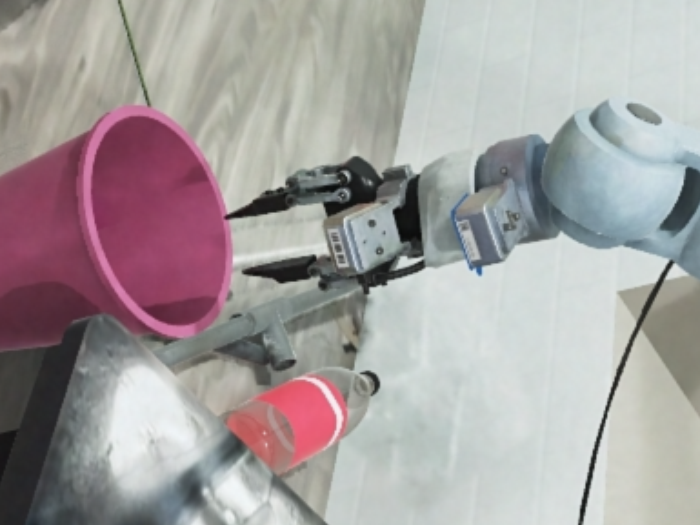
- How far back from the lens is the spot at pixel (204,195)? Use a full sentence.
- Judging by eye, the spot at pixel (204,195) is 1.32 m from the camera.
- Let me know the depth of the grey pipes at (237,329). Use a full sentence.
- The estimated depth of the grey pipes at (237,329) from the camera is 1.65 m.
- Work out which of the spot at pixel (257,351) and the spot at pixel (470,238) is closer to the camera. Use a full sentence.
- Comparing how far the spot at pixel (257,351) and the spot at pixel (470,238) are from the camera, the nearer is the spot at pixel (470,238).
- Relative to the camera, is the spot at pixel (144,226) nearer than the spot at pixel (335,249)? (Y/N)
- N
- depth from camera for the spot at pixel (502,218)
Use a full sentence.
- The distance between the lens and the spot at pixel (502,218) is 1.01 m.
- Tell me how far into the scene the spot at pixel (330,175) sits, measured from the camera. Use a full sentence.
- The depth of the spot at pixel (330,175) is 1.12 m.
